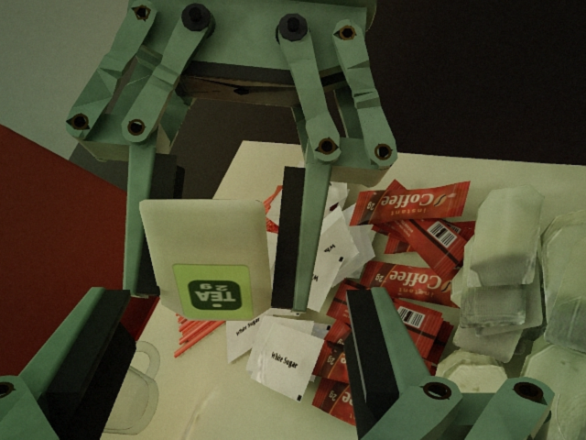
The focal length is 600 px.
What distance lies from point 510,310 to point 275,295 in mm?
161

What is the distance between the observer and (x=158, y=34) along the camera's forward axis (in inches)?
8.58

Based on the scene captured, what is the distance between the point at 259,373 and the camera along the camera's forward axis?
1.414 feet

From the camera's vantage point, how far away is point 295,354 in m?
0.413

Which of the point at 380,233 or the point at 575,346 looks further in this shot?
the point at 380,233

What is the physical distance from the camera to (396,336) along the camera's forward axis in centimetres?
15.7

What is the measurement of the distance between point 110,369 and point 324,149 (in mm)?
100

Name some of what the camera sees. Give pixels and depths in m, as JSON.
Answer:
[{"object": "coffee stick", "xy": [419, 205], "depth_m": 0.401}, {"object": "tea bag", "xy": [211, 245], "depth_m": 0.185}, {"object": "sugar sachet", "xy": [284, 358], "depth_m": 0.417}]

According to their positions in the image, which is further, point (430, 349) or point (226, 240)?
point (430, 349)

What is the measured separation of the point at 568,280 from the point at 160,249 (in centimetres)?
20.4

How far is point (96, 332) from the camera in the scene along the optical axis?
16.0 centimetres

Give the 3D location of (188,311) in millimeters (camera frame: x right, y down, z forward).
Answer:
(-37, 32, 213)

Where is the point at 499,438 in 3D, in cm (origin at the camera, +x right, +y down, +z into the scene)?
(4.0, 4.2, 11.6)

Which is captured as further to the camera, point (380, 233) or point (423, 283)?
point (380, 233)

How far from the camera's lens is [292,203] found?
210 mm

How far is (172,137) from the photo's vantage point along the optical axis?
0.237 metres

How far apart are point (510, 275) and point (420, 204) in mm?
99

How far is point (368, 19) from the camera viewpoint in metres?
0.233
